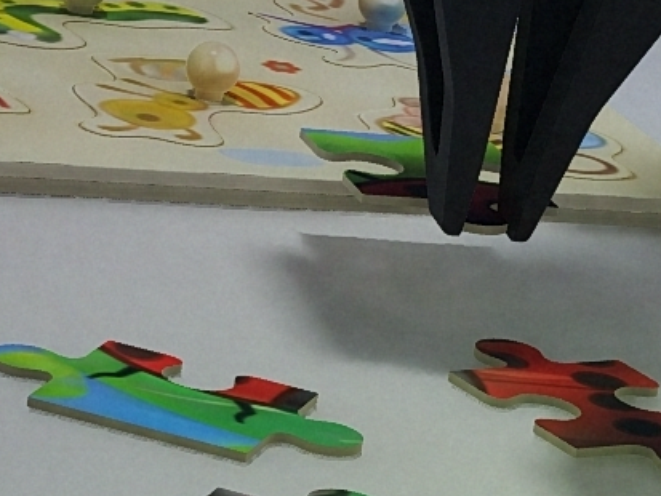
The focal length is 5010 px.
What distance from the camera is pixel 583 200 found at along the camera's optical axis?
3.504 feet

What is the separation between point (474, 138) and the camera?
0.956 m

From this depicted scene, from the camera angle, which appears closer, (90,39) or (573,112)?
(573,112)

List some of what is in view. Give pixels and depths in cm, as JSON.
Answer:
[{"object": "wooden insect peg puzzle board", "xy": [271, 156], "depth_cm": 105.6}]

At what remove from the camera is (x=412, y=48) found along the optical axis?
1162 mm

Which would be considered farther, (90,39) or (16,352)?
(90,39)

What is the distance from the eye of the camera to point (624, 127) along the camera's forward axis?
1.127m

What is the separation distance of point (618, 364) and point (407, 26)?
226 mm

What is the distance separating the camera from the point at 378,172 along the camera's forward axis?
1058 mm

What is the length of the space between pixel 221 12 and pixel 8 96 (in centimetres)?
11.2

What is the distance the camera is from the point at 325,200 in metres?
1.047

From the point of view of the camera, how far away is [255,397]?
3.008ft

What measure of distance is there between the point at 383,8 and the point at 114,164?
0.153 m

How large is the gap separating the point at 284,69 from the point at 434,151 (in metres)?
0.157

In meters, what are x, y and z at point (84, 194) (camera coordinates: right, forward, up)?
(-0.051, 1.028, 0.011)

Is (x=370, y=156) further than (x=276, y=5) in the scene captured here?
No

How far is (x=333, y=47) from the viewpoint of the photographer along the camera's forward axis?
115.2cm

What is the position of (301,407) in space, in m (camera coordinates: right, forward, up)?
(-0.005, 0.916, -0.029)
